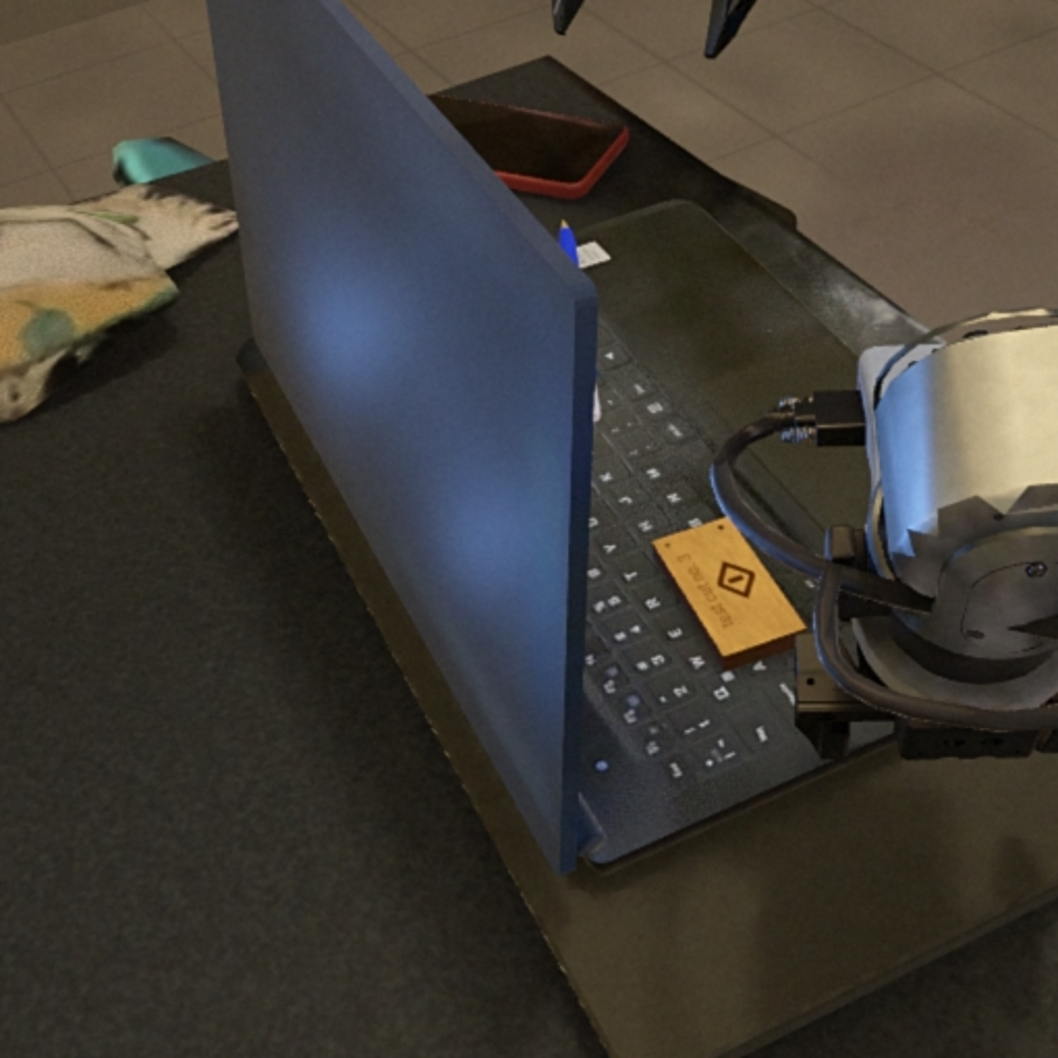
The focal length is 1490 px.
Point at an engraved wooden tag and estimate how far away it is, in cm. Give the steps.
Pixel: (712, 567)
Edge pixels: (689, 616), (765, 569)
Apparent size = √((765 - 689)² + (616 - 569)²) = 89 px
Real size ≈ 3.6 cm
Depth = focal length × real size / apparent size = 1490 × 3.6 / 89 = 60.3 cm
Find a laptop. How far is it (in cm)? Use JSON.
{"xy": [432, 252], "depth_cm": 43.0}
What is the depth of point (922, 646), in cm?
36.6
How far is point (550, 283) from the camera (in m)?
0.35
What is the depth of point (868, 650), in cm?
38.3
